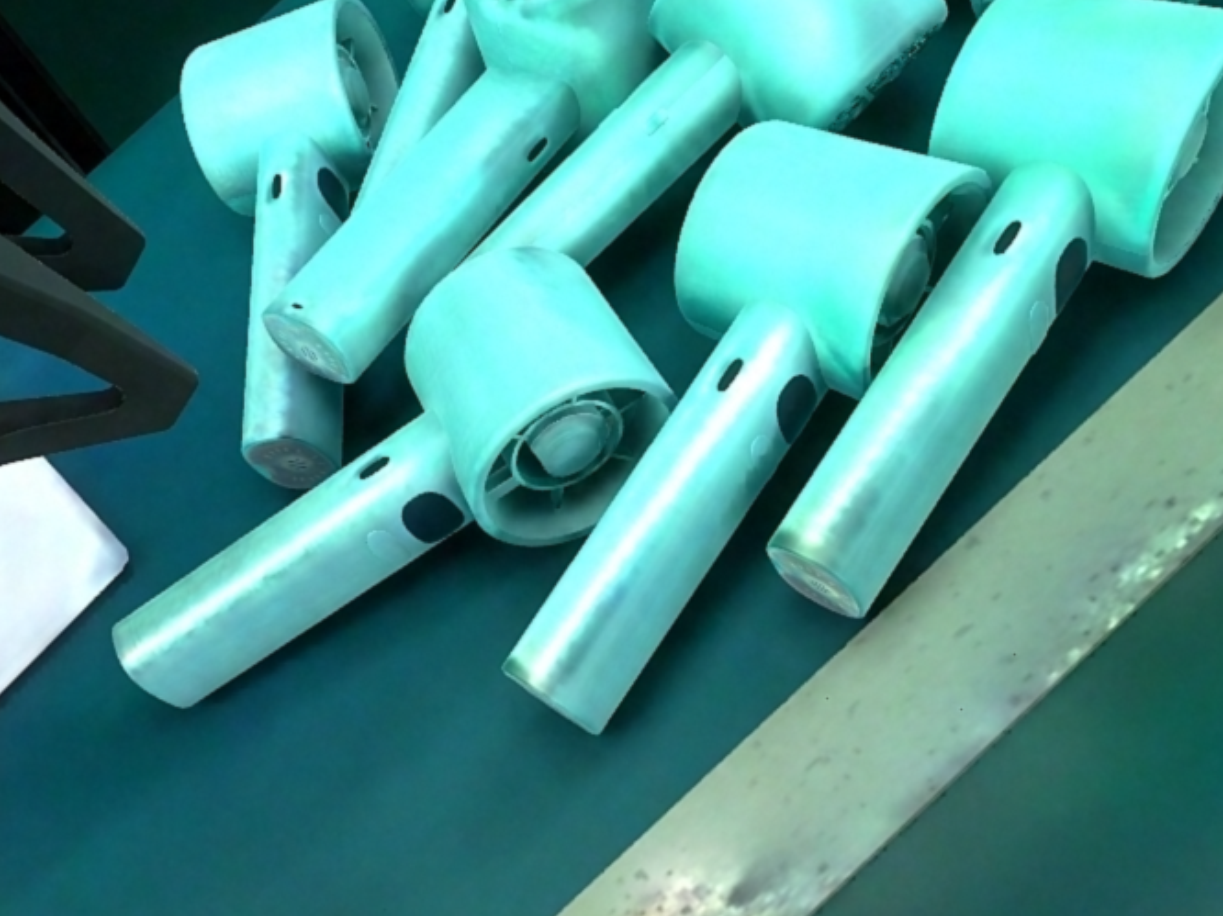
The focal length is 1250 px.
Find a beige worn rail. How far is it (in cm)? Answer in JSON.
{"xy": [1119, 520], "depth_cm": 26.8}
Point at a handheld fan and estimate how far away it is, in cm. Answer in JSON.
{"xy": [516, 412], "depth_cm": 27.3}
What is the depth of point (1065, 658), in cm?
26.0
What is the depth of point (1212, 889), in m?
0.235
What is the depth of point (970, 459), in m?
0.288
